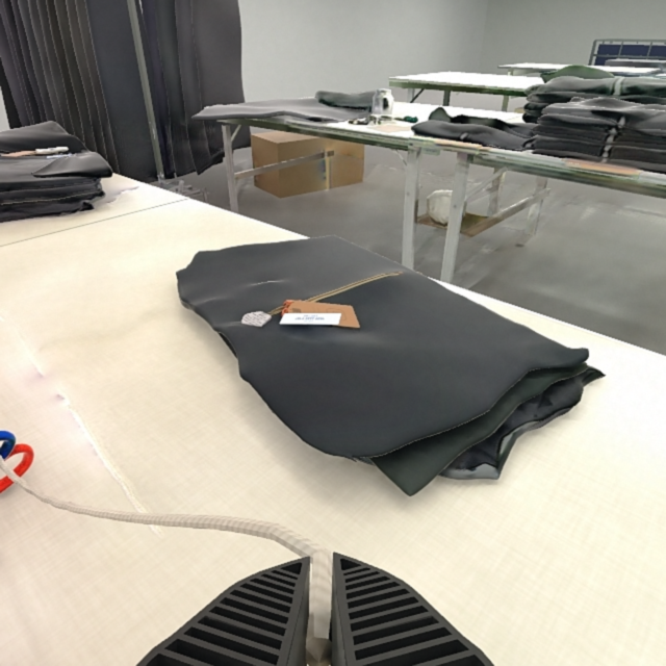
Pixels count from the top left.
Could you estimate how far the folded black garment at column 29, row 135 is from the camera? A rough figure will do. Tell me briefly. 161 centimetres, roughly.
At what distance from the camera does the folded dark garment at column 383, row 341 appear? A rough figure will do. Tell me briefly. About 70 centimetres from the camera.
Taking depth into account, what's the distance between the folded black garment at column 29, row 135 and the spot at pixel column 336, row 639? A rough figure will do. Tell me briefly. Approximately 194 centimetres.
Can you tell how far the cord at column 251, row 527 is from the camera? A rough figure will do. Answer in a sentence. I'd estimate 18 centimetres.
